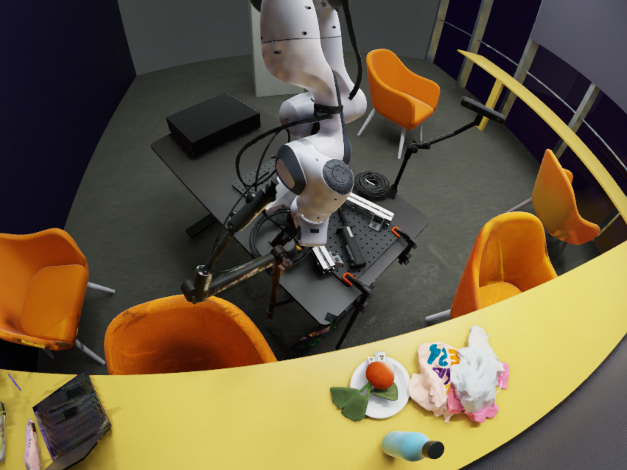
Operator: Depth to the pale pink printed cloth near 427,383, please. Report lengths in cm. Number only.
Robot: 66
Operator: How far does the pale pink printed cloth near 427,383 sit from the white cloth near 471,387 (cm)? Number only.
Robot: 12
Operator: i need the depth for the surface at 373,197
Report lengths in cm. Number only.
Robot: 108
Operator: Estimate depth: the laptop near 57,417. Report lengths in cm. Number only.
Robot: 49
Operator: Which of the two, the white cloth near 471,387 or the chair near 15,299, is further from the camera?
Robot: chair
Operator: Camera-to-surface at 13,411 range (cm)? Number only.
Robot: 44
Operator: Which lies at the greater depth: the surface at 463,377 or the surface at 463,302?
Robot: surface at 463,302
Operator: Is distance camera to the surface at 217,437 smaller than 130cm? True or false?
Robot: true
